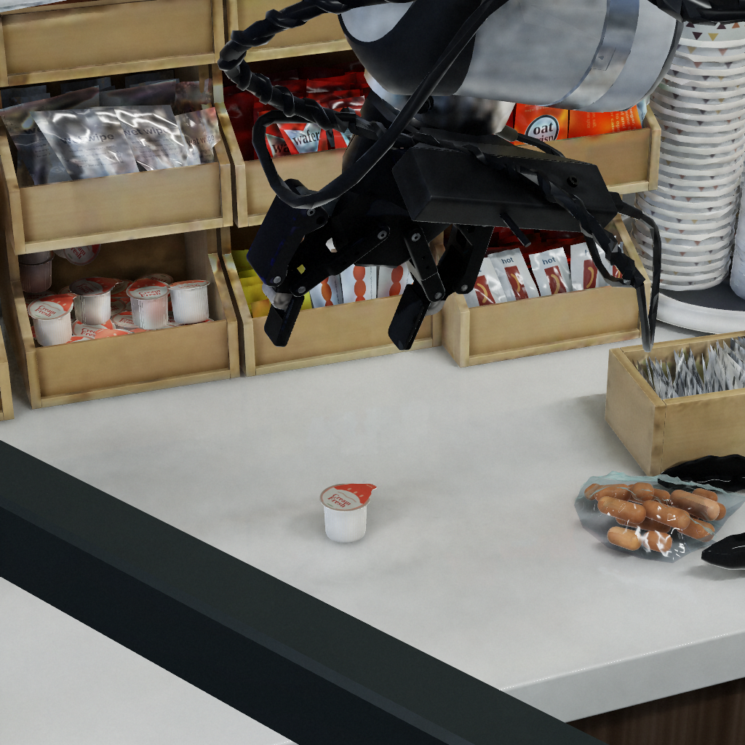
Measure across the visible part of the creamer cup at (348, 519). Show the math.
Real size ≈ 4.2 cm
Edges: (348, 483), (348, 542)
Size in the image = 542 - 483 = 59 px
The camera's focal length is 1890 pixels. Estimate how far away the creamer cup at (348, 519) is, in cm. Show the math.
Depth = focal length × real size / size in the image = 1890 × 4.2 / 59 = 134.5 cm
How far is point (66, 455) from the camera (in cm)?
139.5
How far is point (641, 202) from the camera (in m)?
1.58
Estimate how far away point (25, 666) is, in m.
1.18
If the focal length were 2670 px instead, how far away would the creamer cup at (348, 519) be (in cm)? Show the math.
Depth = focal length × real size / size in the image = 2670 × 4.2 / 59 = 190.1 cm
